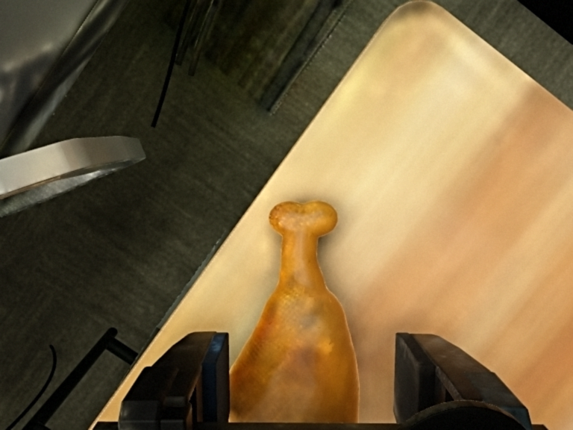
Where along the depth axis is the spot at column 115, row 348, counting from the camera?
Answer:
522 mm
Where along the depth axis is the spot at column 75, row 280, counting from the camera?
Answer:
752 mm
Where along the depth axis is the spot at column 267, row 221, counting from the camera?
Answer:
179 mm
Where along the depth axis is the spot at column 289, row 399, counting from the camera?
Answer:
152 mm
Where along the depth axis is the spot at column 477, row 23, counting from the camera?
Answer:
714 mm
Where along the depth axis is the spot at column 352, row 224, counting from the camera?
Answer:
180 mm
